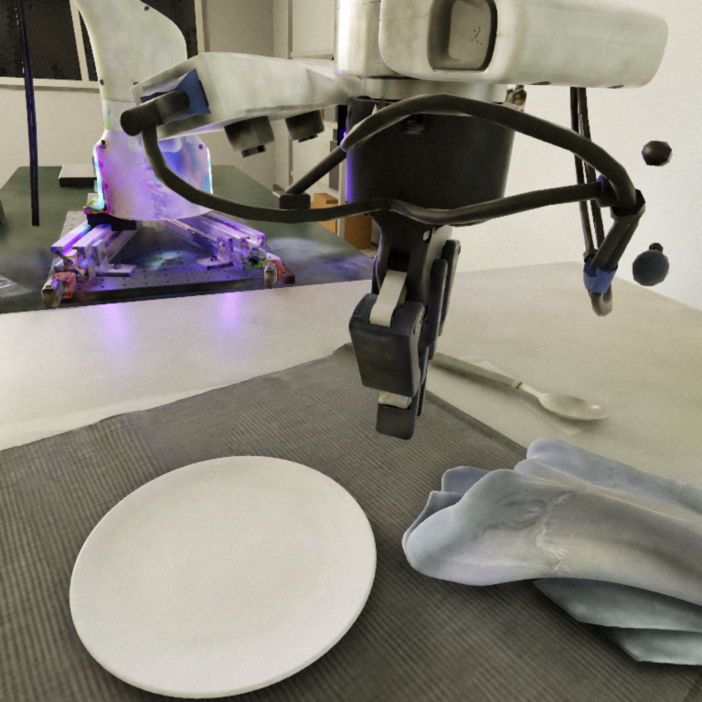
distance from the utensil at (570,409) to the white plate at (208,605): 304 millimeters
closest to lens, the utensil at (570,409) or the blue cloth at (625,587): The blue cloth
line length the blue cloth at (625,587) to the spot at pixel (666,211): 1588 millimeters
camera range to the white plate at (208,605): 235 millimeters
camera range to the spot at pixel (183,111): 186 millimeters
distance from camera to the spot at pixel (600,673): 226 millimeters
